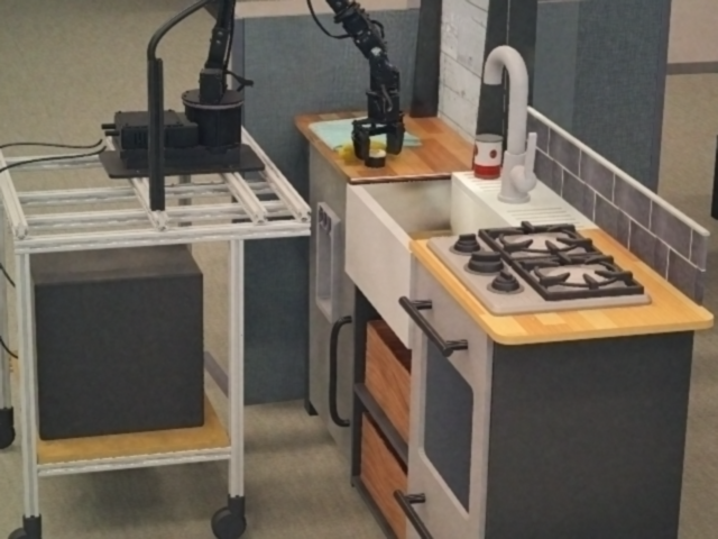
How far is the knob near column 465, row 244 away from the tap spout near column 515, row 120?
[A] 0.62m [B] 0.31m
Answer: B
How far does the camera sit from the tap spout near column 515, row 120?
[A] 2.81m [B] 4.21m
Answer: A
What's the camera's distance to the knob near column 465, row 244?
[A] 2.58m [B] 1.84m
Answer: A
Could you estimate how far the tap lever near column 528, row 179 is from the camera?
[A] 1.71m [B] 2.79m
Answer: B
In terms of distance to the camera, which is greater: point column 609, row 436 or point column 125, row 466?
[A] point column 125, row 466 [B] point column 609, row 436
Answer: A
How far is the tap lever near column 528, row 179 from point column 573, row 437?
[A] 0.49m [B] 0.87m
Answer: A
